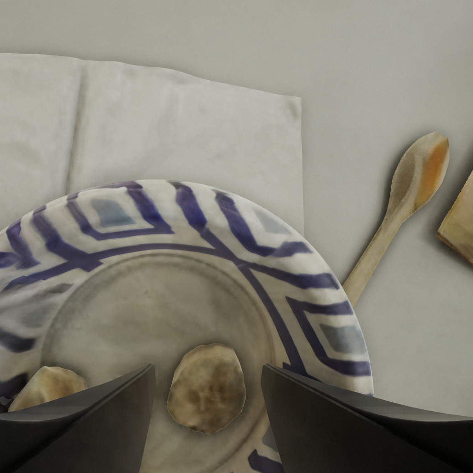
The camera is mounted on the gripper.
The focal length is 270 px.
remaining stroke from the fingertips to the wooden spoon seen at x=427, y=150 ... 2.6 in
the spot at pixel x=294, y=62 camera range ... 5.5 in
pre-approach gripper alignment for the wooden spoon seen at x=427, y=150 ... right: 4.5 in, up: 3.2 in
